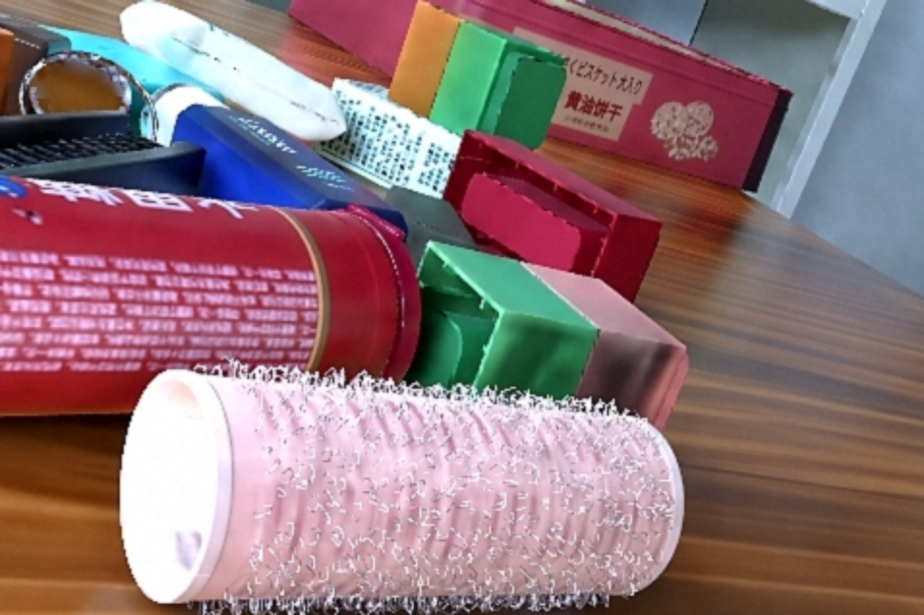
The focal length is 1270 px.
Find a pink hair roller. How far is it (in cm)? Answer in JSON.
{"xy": [292, 457], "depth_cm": 14.2}
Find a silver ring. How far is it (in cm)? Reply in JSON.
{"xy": [93, 87], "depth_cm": 30.9}
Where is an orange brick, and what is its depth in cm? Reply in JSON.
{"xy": [416, 51], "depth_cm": 39.5}
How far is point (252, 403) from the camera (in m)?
0.143
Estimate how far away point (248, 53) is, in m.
0.360
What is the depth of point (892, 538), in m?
0.272
